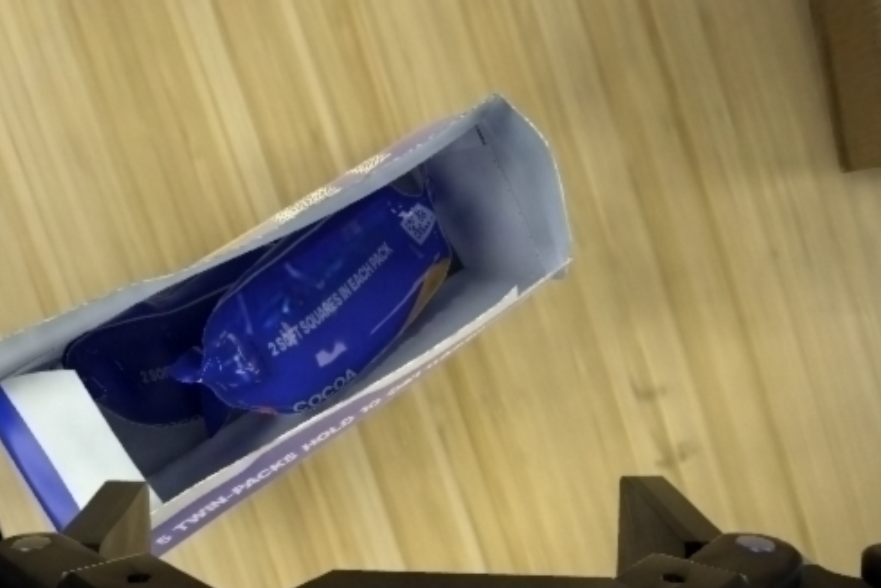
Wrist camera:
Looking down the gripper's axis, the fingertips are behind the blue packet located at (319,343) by 156 mm.
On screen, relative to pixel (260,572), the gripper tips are higher.
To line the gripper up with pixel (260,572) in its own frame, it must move 105 mm down.
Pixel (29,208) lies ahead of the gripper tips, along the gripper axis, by 236 mm.
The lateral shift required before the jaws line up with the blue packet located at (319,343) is 16 mm left.
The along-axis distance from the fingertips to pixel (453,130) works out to 94 mm.
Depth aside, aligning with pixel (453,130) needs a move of 24 mm right and 82 mm up.
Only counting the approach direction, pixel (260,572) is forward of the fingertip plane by 238 mm.
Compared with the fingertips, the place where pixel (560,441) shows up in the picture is higher.
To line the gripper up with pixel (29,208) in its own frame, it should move 144 mm left and 60 mm up.
